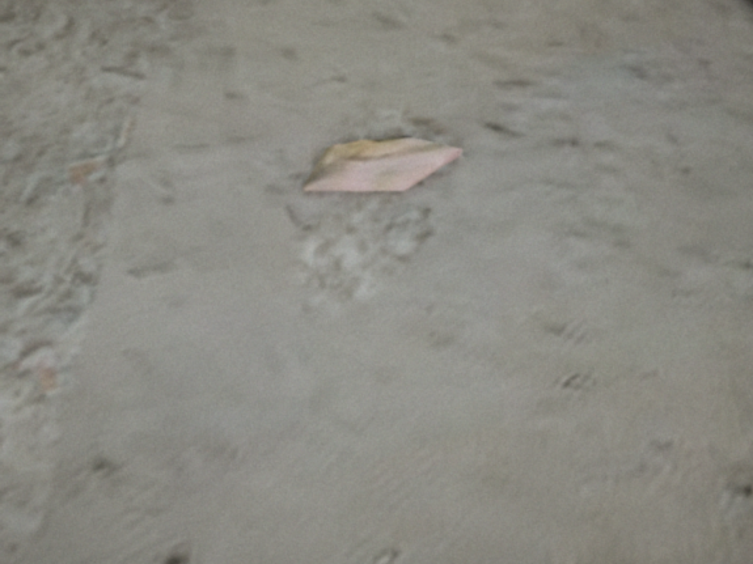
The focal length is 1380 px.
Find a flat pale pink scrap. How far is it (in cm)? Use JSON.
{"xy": [371, 161], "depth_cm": 89.5}
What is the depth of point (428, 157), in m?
0.897
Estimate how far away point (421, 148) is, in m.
0.902
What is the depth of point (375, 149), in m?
0.900
